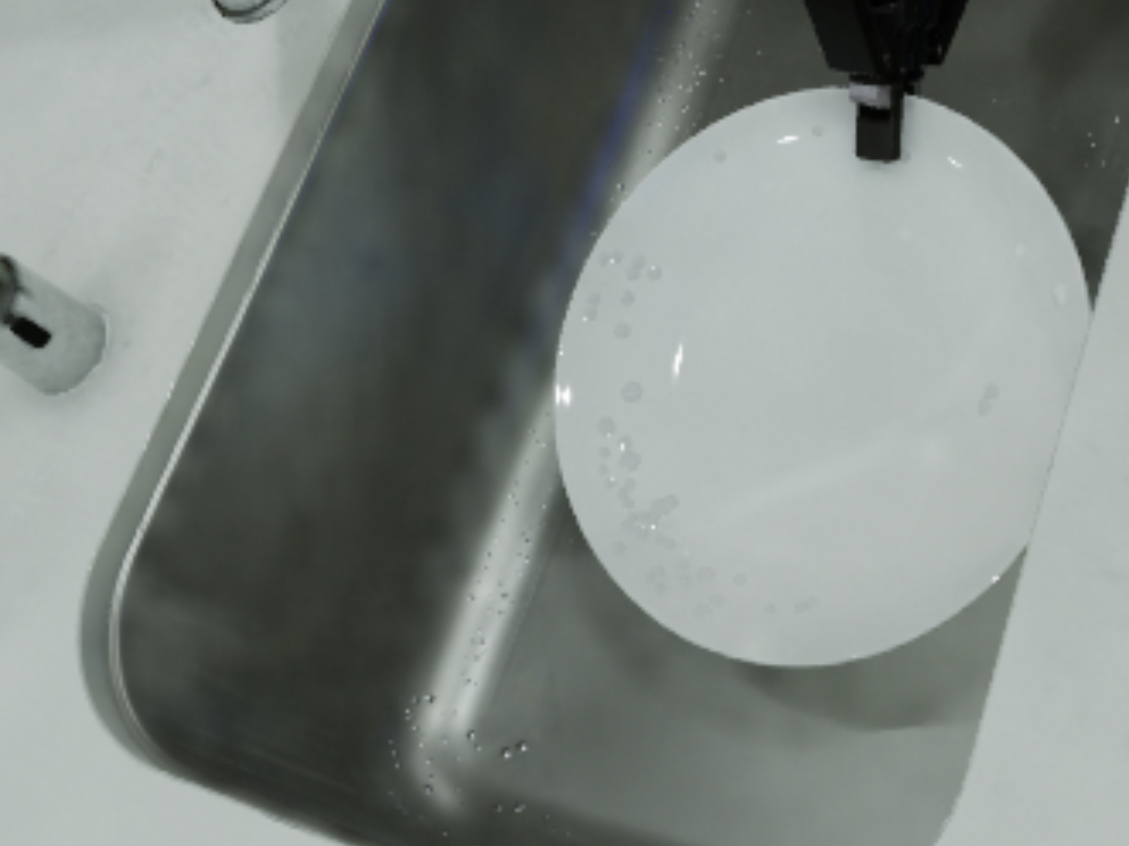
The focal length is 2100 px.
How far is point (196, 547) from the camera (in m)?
0.961
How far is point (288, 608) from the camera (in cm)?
101.2
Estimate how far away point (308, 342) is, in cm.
101.1
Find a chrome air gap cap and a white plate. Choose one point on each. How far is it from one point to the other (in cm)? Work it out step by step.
Chrome air gap cap: at (59, 353), depth ≈ 95.0 cm
White plate: at (833, 308), depth ≈ 99.0 cm
Offset across the image ≈ 35.4 cm
Depth offset = 99.0 − 95.0 = 4.0 cm
Distance = √(offset across the image² + depth offset²) = √(35.4² + 4.0²) = 35.6 cm
